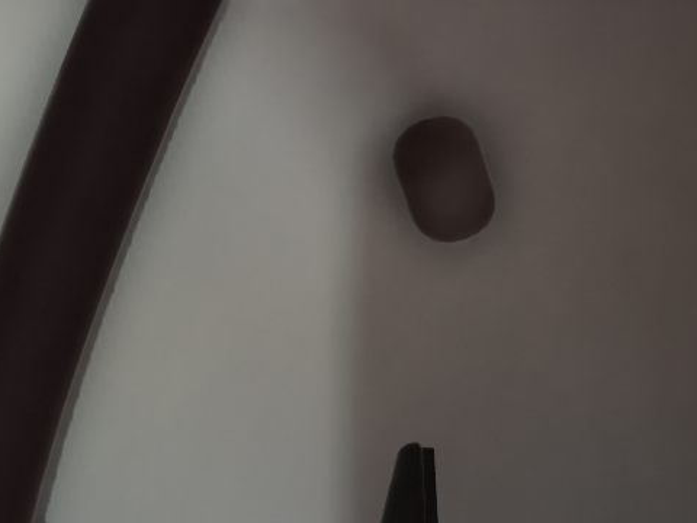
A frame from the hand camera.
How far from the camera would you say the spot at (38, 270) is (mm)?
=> 140 mm.
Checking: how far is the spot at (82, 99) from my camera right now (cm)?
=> 13.4 cm.
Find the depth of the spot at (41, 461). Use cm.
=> 15.5 cm.
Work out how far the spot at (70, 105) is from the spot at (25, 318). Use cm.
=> 2.9 cm.
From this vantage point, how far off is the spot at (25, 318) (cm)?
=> 14.3 cm.
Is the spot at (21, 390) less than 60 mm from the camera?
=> No.
